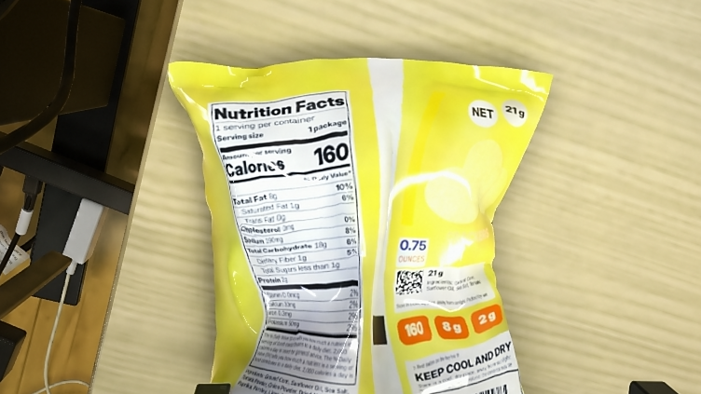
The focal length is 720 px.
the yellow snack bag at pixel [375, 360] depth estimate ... 0.23 m.
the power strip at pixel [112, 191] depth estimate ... 0.82 m.
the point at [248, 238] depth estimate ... 0.23 m.
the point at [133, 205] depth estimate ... 0.26 m.
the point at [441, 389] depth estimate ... 0.23 m.
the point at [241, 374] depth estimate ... 0.24 m.
